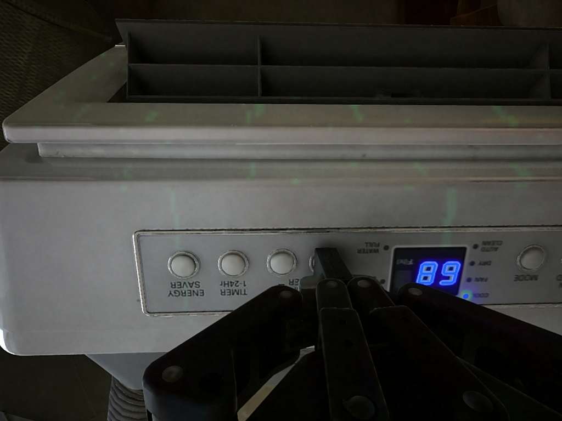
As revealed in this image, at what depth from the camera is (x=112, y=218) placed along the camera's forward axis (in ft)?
0.523

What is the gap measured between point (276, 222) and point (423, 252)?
0.081 m

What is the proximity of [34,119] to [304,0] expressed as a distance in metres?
0.849

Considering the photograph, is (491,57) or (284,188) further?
(491,57)

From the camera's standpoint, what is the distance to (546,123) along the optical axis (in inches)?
6.67

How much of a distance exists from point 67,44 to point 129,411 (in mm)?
575

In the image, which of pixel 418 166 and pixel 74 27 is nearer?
pixel 418 166

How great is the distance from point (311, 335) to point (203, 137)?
0.104 meters

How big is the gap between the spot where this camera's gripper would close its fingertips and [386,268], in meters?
0.034

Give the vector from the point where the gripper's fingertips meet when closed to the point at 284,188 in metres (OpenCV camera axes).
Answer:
(-0.022, -0.040, -0.011)

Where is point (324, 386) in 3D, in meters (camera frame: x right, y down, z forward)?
(0.011, 0.043, 0.080)

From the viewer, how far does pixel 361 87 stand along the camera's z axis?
8.58 inches

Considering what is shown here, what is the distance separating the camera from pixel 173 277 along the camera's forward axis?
169mm

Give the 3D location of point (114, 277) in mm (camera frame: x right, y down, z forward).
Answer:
(-87, 35, 168)

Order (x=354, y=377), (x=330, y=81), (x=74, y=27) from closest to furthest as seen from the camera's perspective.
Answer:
(x=354, y=377) < (x=330, y=81) < (x=74, y=27)

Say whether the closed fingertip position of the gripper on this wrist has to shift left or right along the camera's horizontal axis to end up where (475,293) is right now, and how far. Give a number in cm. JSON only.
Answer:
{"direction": "right", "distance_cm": 8.6}

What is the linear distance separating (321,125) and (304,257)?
0.069 metres

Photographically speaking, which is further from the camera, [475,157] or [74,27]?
[74,27]

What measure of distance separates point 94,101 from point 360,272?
176mm

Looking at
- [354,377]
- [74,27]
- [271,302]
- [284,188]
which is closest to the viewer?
[354,377]

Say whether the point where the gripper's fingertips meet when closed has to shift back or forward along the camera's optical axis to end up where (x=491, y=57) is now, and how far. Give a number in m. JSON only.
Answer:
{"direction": "forward", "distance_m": 0.050}

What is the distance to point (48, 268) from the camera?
0.542ft

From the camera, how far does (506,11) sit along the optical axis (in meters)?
0.481

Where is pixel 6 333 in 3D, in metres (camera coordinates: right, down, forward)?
(-0.149, 0.067, 0.175)

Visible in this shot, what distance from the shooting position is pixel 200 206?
0.524 ft

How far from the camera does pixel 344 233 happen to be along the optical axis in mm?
167

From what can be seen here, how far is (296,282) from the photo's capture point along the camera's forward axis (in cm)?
17.4
